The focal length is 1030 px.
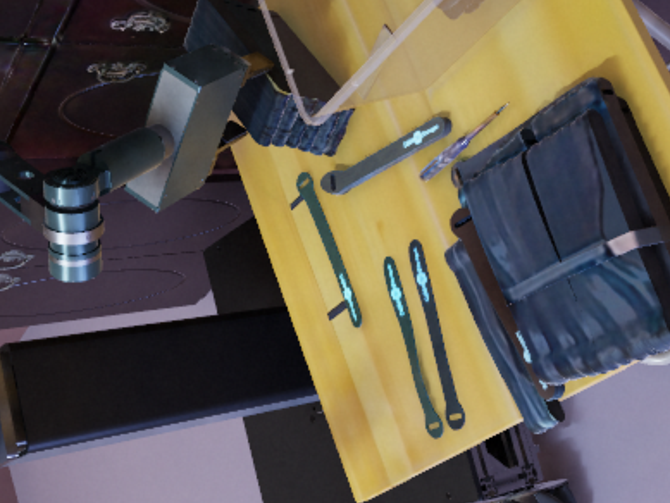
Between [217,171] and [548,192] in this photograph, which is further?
[217,171]

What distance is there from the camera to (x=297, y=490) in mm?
1761

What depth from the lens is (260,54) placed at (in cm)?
109.6

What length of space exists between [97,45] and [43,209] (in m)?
0.640

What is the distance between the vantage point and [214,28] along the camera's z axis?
116.6 cm

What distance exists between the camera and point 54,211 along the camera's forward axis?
2.875ft

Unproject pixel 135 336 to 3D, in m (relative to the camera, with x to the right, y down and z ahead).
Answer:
(-0.267, 0.114, 1.375)

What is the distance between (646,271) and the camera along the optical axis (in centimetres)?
79.4

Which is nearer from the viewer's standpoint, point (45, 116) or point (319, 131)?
point (319, 131)

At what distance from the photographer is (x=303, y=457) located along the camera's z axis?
1.737 m

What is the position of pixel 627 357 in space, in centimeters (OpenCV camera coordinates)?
(23.1, 8.4, 81.6)

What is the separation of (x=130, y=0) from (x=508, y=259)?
29.77 inches

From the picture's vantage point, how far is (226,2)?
1202mm

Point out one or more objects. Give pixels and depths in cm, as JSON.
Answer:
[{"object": "black strap", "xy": [446, 378], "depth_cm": 107.0}]

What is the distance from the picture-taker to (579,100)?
0.863 m

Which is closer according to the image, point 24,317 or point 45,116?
point 45,116

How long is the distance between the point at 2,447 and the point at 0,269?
2.339 ft

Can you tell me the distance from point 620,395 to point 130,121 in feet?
2.902
